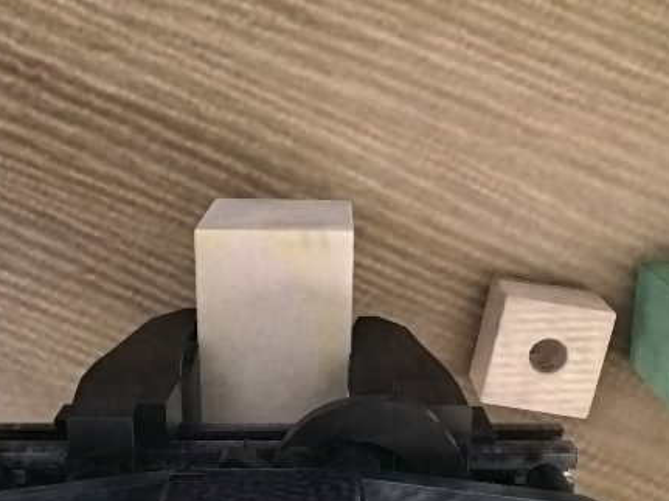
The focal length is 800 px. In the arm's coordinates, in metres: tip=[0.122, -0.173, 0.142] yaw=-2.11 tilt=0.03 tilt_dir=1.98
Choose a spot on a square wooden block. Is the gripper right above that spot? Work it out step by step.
Square wooden block: at (533, 340)
Spot straight below the gripper: (286, 296)
Error right in the picture ≈ 0.064 m
Error up in the picture ≈ -0.005 m
Picture right, in the arm's axes = (cos(yaw), sin(yaw)) = (cos(-2.11), sin(-2.11)) = (-0.513, -0.858)
Picture up, in the arm's axes = (-sin(yaw), cos(yaw)) = (0.858, -0.513)
Move = error right * picture right + error up * picture up = 0.064 * (-0.513, -0.858) + (-0.005) * (0.858, -0.513) = (-0.037, -0.052) m
New position = tip + move = (0.122, -0.173) + (-0.037, -0.052) = (0.085, -0.225) m
Length of the move = sqrt((-0.037)^2 + (-0.052)^2) = 0.064 m
Lined up (within 0.02 m)? 0.064 >= 0.02, so no
